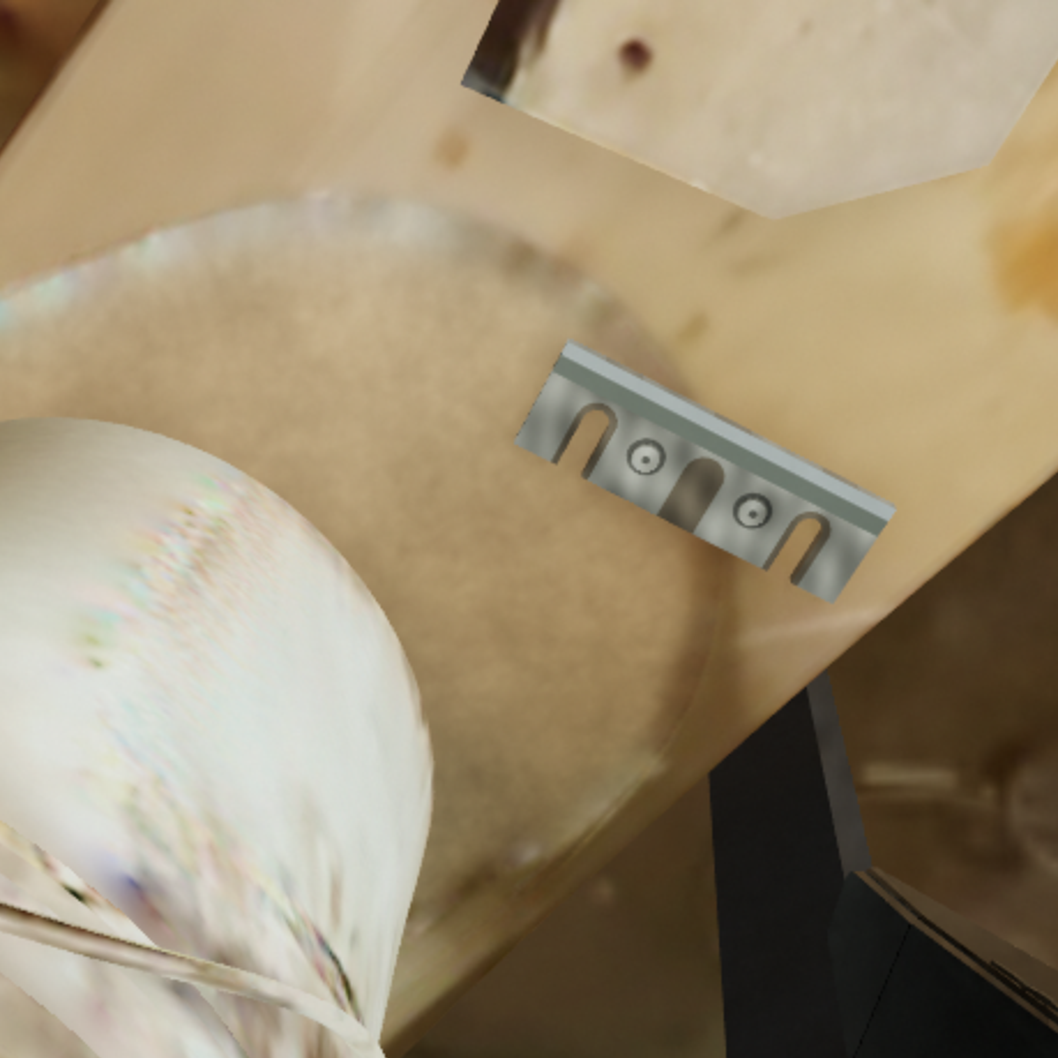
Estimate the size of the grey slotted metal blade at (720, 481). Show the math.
Physical span ≈ 8.5 cm
Edge pixels: (541, 390), (865, 555)
Span in the image = √((865 - 541)² + (555 - 390)²) = 364 px
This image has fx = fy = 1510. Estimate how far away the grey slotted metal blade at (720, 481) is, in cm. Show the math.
Distance = focal length × physical span / span in the image = 1510 × 8.5 / 364 = 35.3 cm
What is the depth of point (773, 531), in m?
0.353
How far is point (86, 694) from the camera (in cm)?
26.2
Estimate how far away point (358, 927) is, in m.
0.296
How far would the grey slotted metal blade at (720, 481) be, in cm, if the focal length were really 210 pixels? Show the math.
Distance = focal length × physical span / span in the image = 210 × 8.5 / 364 = 4.9 cm
